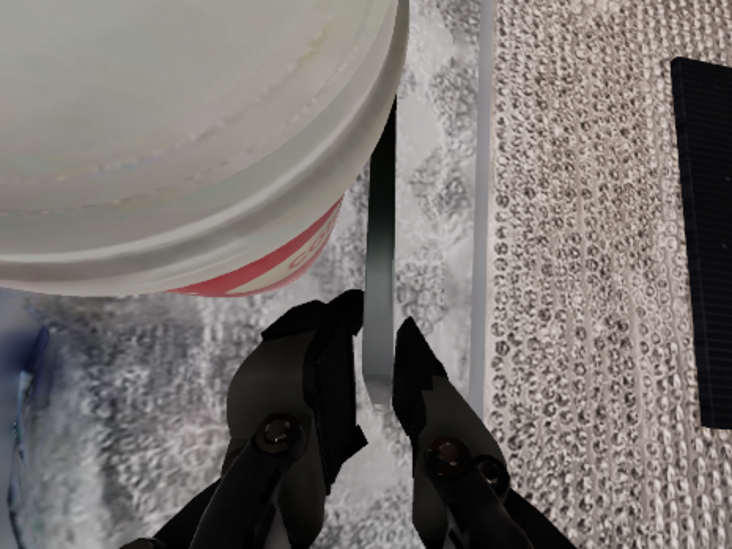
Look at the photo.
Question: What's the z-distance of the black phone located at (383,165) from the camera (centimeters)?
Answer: 9.8 cm.

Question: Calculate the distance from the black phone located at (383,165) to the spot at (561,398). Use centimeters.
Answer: 12.1 cm.

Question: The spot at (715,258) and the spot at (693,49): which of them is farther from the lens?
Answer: The spot at (693,49).

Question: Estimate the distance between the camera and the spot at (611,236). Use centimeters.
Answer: 16.6 cm.

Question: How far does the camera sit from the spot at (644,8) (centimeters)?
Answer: 19.3 cm.

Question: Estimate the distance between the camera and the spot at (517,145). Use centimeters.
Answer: 16.8 cm.

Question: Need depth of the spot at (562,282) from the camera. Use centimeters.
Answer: 15.9 cm.

